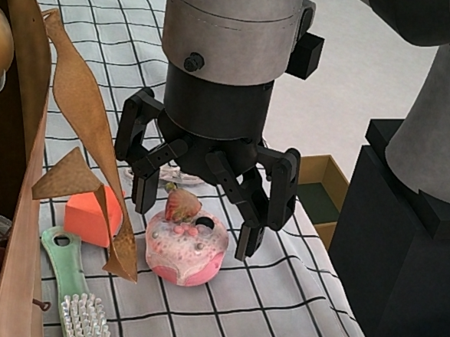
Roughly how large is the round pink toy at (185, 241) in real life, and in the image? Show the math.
Actual size ≈ 6.8 cm
Endpoints: (168, 280), (202, 205)
Size in the image = √((202 − 168)² + (280 − 205)²) = 82 px
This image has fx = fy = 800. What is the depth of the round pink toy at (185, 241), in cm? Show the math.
Distance = focal length × actual size / size in the image = 800 × 6.8 / 82 = 66.3 cm
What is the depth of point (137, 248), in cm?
67.0
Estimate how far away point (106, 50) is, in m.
0.923
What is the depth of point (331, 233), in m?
1.349
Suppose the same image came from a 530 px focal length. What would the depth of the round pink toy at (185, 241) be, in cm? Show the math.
Distance = focal length × actual size / size in the image = 530 × 6.8 / 82 = 44.0 cm
